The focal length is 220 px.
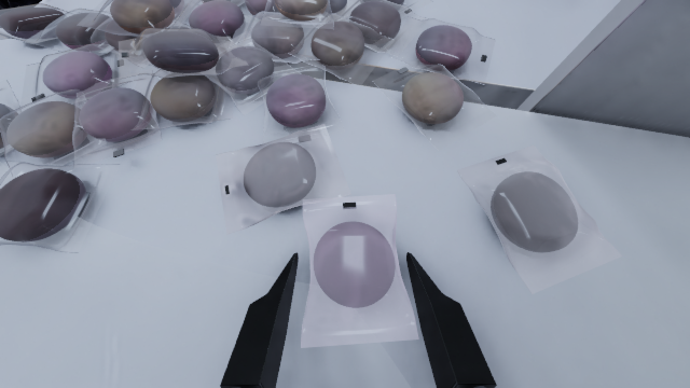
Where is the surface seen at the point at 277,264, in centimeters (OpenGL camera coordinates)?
(-4.1, -4.3, -13.8)

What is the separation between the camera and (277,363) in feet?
0.285

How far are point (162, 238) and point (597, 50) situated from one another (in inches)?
11.53

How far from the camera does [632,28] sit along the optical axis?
123 millimetres

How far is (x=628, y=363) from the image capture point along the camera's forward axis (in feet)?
0.388

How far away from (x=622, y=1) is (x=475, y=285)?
0.176 m

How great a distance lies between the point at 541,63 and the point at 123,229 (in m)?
0.350

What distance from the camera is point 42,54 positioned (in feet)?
0.693

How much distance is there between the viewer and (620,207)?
15.1cm

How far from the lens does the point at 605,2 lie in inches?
9.00

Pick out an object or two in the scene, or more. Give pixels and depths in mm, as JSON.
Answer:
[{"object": "mauve packaged disc", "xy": [368, 265], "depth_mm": 118}, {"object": "tan wrapped disc", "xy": [50, 128], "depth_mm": 152}]

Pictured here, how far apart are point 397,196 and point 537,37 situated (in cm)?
21.4

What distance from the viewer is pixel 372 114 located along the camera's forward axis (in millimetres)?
182

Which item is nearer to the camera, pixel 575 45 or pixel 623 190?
pixel 623 190

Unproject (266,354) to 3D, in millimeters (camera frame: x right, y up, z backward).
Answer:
(-26, -54, -75)

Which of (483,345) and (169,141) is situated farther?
(169,141)

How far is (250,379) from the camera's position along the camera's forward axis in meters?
0.070

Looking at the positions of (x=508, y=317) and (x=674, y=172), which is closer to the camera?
(x=508, y=317)
